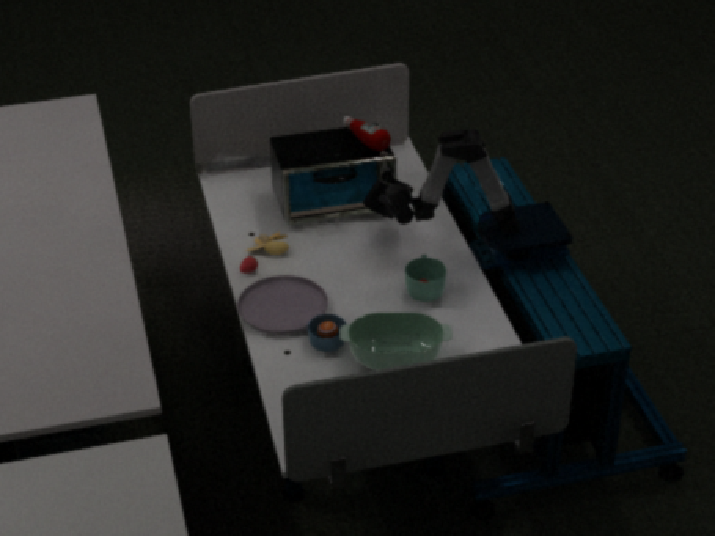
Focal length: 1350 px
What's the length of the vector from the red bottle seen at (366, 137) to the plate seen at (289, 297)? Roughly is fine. 0.6 metres
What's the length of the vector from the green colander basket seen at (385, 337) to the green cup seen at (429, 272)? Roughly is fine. 0.3 metres
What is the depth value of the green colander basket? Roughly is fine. 3.9 metres
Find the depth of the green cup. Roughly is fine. 4.1 metres
